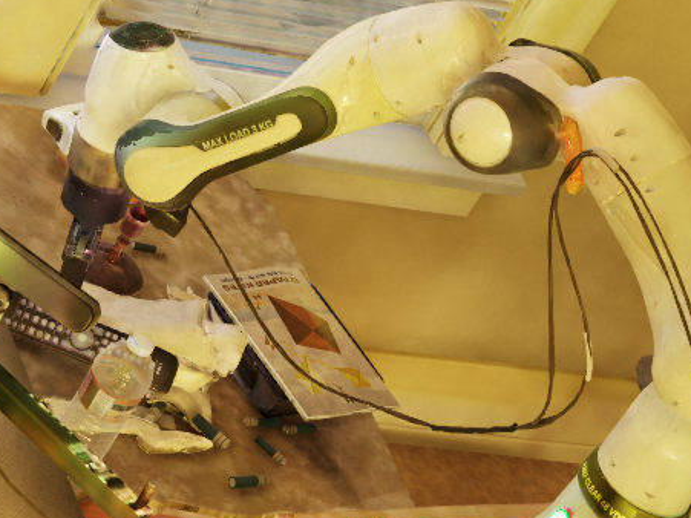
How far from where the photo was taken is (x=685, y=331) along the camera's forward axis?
12.294 ft

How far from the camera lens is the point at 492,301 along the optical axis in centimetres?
544.1

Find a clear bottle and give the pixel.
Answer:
(118,371)

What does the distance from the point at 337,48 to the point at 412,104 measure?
0.323ft

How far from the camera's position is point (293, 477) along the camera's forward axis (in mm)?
4413

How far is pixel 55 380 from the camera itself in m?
4.333

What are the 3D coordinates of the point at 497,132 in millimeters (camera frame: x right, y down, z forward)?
(151, -125, 3856)

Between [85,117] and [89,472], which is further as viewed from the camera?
[85,117]

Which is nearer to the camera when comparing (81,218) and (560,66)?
(560,66)

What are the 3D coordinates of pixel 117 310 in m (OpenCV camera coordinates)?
(-0.259, 0.058, 4.420)

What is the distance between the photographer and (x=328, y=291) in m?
5.308

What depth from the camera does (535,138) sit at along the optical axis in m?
3.860

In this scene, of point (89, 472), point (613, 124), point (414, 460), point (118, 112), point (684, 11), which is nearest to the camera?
point (89, 472)

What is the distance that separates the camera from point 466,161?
12.754 ft

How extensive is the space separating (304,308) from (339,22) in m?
0.519

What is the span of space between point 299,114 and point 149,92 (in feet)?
0.710

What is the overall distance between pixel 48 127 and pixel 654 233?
0.745 metres

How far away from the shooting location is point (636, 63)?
5172mm
